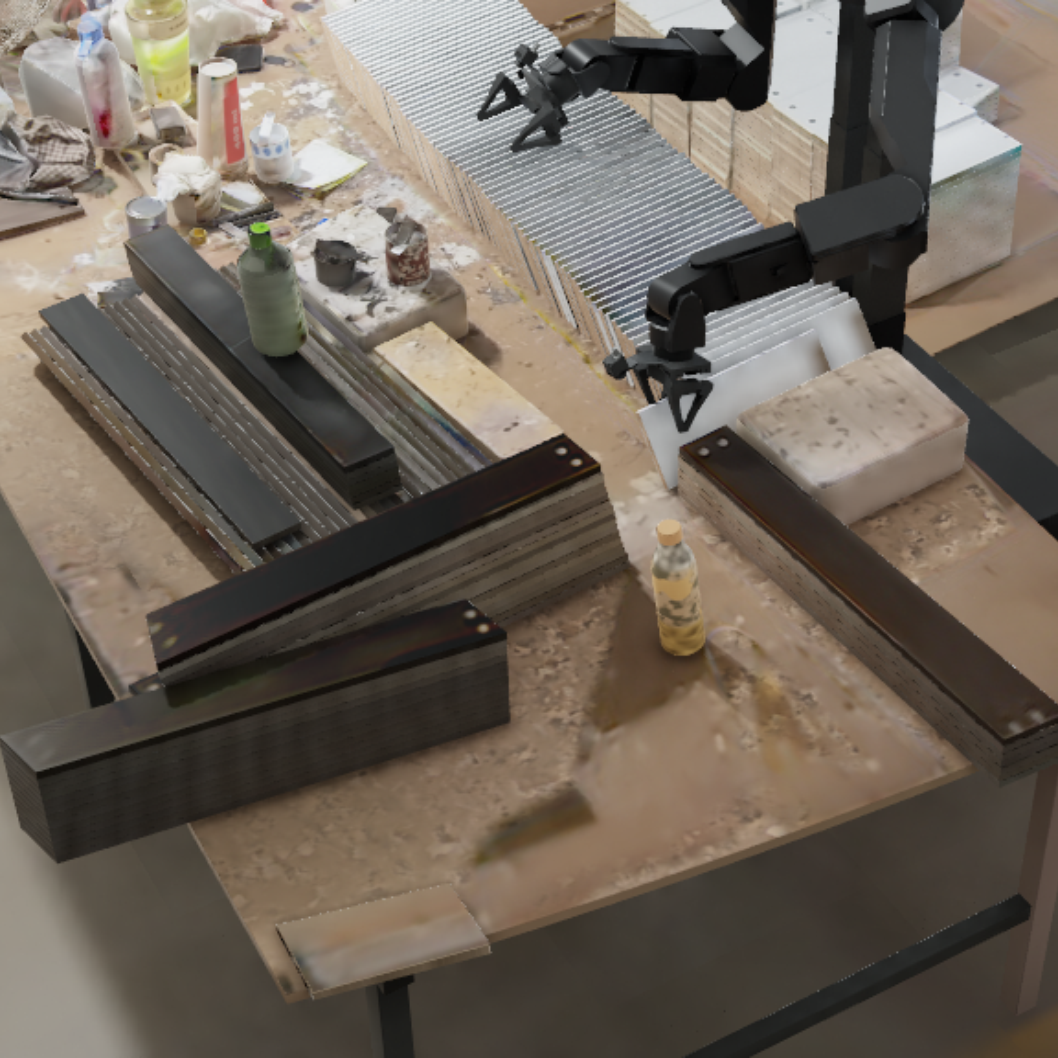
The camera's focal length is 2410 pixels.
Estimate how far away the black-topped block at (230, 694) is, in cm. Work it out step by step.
Real size ≈ 59.6 cm
Opposite edges: (16, 758), (488, 618)
Apparent size = √((488 - 16)² + (758 - 618)²) = 492 px
Depth = focal length · real size / apparent size = 2410 · 59.6 / 492 = 291.9 cm
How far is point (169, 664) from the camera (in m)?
2.843
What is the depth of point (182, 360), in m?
3.546
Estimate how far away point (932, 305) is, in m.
4.758
